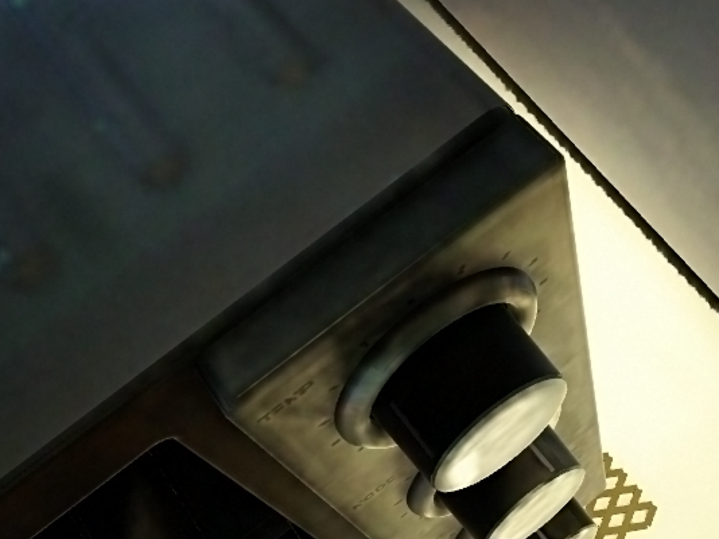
**Depth estimate for pixel (51, 108), please. Measure in metres. No need to be exact. Answer in a sentence.**
Pixel (51, 108) sits 0.19 m from the camera.

**Tell me the distance between pixel (124, 426) and pixel (496, 20). Measure in metres. No need to be exact. Answer in a sentence.**
A straight line from pixel (124, 426) to pixel (496, 20) would be 0.30 m long.

**Which one is more distant from the lens: pixel (555, 16) or pixel (496, 20)? Answer in a sentence.**
Of pixel (555, 16) and pixel (496, 20), the one farther from the camera is pixel (496, 20).

**From the camera, how far is pixel (226, 88) in metres? No need to be exact. Answer in a sentence.**
Pixel (226, 88) has a depth from the camera of 0.18 m.

**Where along the depth axis is pixel (665, 430), counting from the camera in metres? No need to be exact. Answer in a sentence.**
The distance between the lens and pixel (665, 430) is 0.38 m.

**Which of pixel (124, 426) or pixel (625, 441) is the shorter distance from the camera? Answer in a sentence.**
Pixel (124, 426) and pixel (625, 441) differ in depth, and the closer of them is pixel (124, 426).

**Estimate the distance that separates pixel (555, 16) and pixel (226, 88). Measure in metres. No need to be exact. Answer in a sentence.**
As the crow flies, pixel (555, 16) to pixel (226, 88) is 0.20 m.

